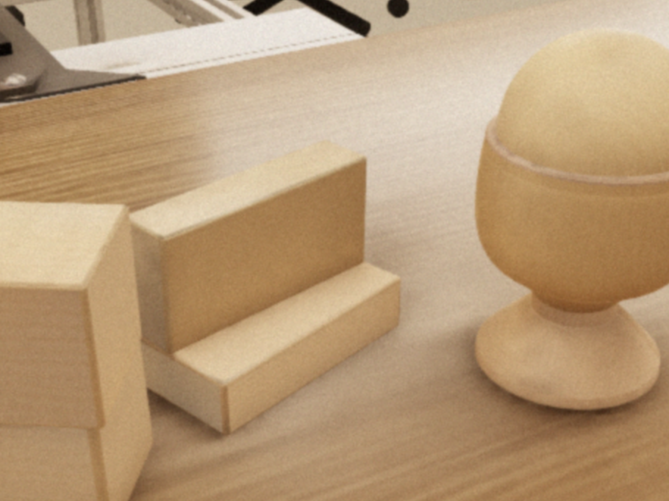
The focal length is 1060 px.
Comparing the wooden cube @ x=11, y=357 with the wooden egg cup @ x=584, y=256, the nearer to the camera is the wooden cube.
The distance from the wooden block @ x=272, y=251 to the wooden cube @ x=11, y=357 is 3.1 inches.
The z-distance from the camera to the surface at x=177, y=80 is 16.9 inches.
